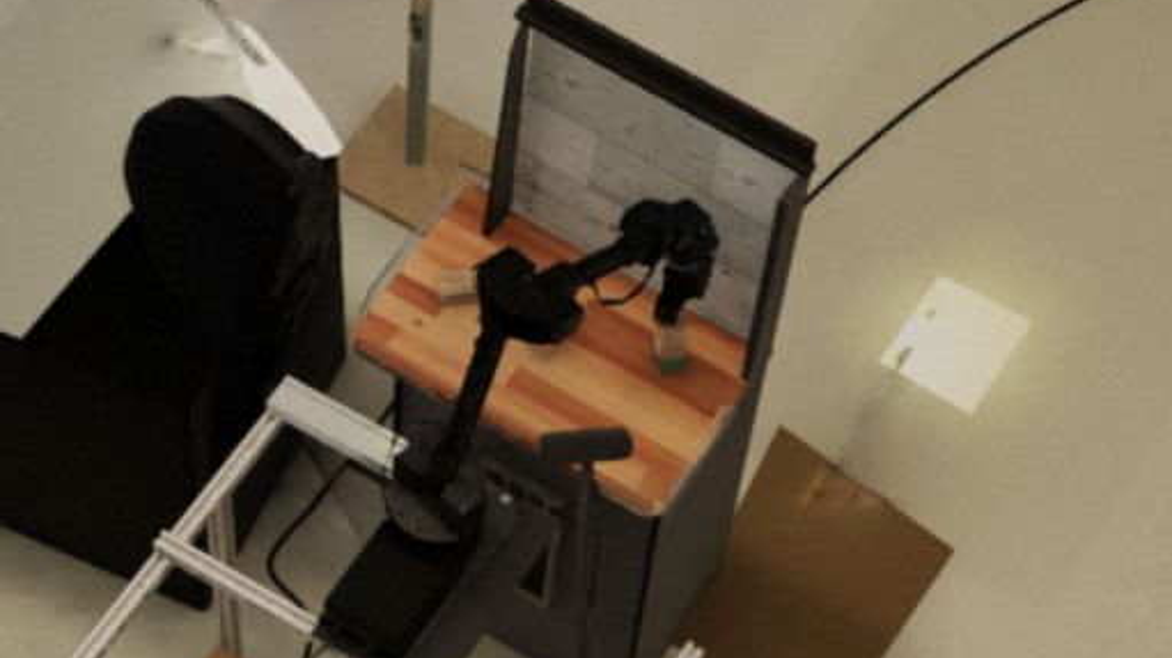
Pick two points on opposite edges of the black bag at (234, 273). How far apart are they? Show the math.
Physical span ≈ 18.6 cm
Endpoints: (169, 293), (327, 246)
Span in pixels = √((327 - 169)² + (293 - 246)²) = 165 px
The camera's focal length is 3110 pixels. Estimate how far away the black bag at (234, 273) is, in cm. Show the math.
Distance from the camera = focal length · physical span / span in pixels = 3110 · 18.6 / 165 = 350.6 cm
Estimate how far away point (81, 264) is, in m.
3.444
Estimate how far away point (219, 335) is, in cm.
339.6
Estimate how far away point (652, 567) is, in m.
3.490
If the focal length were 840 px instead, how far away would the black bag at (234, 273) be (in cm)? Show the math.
Distance from the camera = focal length · physical span / span in pixels = 840 · 18.6 / 165 = 94.7 cm
